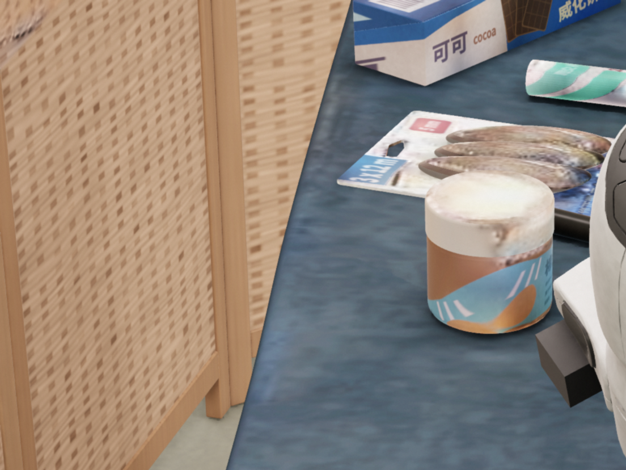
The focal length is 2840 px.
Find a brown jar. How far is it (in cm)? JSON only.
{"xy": [489, 300], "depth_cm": 160.9}
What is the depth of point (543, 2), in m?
2.014
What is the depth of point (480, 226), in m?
1.588
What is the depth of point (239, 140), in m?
2.895
